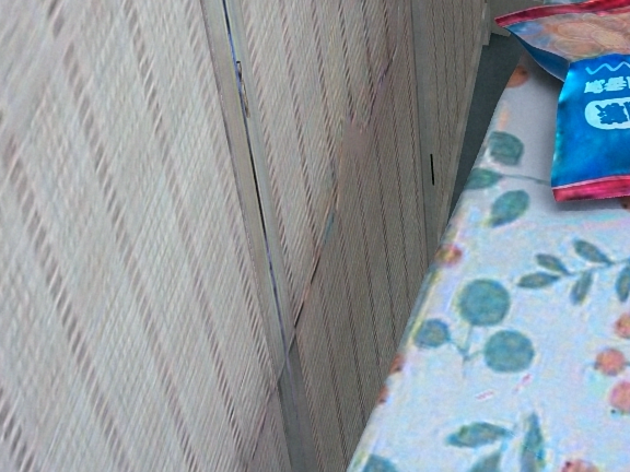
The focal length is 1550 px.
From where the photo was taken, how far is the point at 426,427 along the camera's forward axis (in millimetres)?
917

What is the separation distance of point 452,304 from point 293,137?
0.603 ft

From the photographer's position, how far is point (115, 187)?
2.374 ft

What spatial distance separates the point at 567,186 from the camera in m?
0.991

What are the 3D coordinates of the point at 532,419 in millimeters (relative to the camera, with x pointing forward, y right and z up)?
(915, 128, -108)

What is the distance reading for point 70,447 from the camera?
0.706m

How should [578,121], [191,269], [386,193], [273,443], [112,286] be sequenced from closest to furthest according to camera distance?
1. [112,286]
2. [191,269]
3. [578,121]
4. [273,443]
5. [386,193]

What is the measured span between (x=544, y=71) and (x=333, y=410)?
1.312ft

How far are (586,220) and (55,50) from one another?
469 millimetres

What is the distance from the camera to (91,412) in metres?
0.728

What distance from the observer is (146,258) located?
780 millimetres

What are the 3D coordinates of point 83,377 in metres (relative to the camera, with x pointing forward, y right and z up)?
(0.712, -0.106, -0.065)

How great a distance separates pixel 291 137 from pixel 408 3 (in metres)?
0.431

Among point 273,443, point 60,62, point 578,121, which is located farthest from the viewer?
point 273,443

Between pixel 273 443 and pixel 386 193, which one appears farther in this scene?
pixel 386 193

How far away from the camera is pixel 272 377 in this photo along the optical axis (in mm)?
1095

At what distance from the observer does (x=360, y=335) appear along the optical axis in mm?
1435

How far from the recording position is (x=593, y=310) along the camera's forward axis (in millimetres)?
958

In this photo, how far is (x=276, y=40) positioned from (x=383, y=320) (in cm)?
60.1

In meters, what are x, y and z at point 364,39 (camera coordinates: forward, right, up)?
(1.280, 0.041, 0.162)

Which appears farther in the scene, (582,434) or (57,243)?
(582,434)

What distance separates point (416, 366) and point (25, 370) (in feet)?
1.153

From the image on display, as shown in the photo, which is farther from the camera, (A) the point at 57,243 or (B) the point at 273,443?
(B) the point at 273,443
